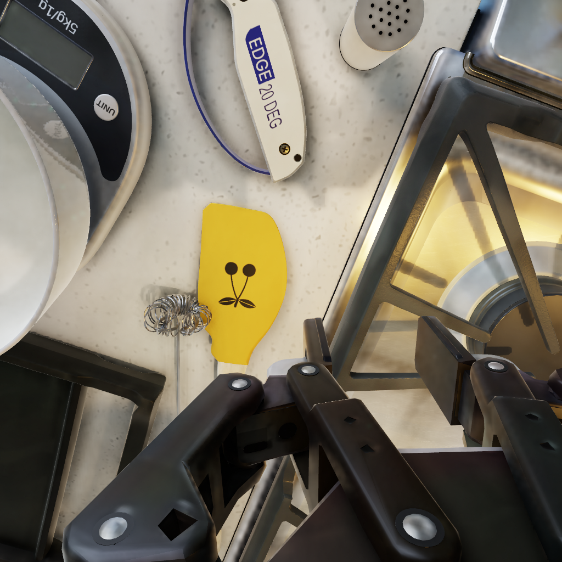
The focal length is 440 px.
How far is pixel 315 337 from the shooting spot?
14.5 cm

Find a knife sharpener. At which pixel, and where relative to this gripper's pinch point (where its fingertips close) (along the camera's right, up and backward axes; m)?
(269,71), offset (-0.039, 0.147, -0.094)

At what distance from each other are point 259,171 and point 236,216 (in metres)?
0.036

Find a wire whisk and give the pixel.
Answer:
[174, 312]

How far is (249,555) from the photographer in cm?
36.5

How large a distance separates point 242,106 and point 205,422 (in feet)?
0.759

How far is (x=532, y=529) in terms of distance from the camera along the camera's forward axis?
0.236ft

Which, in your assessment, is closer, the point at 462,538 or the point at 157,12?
the point at 462,538

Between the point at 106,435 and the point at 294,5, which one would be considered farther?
the point at 106,435

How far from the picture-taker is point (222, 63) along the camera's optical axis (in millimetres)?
273

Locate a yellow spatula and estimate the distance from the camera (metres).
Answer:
(256, 288), 0.311 metres

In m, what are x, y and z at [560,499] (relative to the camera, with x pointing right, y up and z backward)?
(0.044, -0.035, -0.070)

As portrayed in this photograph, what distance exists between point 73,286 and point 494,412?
0.308m

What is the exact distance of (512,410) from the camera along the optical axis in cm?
9.3

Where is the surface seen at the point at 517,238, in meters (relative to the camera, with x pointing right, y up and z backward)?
(0.138, 0.025, -0.258)

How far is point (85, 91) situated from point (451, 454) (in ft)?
0.885

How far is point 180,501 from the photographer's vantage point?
0.076 meters

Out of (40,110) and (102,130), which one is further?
(102,130)

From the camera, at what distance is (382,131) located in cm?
28.2

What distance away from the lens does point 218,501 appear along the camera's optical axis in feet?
0.327
